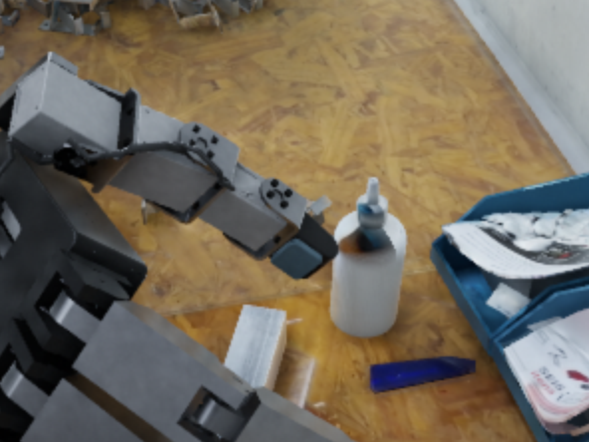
[request] Work out how far pixel (x=319, y=259) is from the camera's viewpoint.
(a) 2 inches
(b) 18 inches
(c) 9 inches
(d) 5 inches
[reply] b
[request] For pixel (x=430, y=48) and pixel (x=377, y=279), which is farther from the camera?
(a) pixel (x=377, y=279)
(b) pixel (x=430, y=48)
[reply] b
[request] Could you check which is nearer to the camera, pixel (x=257, y=48) or pixel (x=243, y=327)?
(a) pixel (x=257, y=48)
(b) pixel (x=243, y=327)
[reply] b
[request] Would pixel (x=257, y=38) be farther from the viewpoint than pixel (x=283, y=277)?
(a) No
(b) Yes
[reply] b
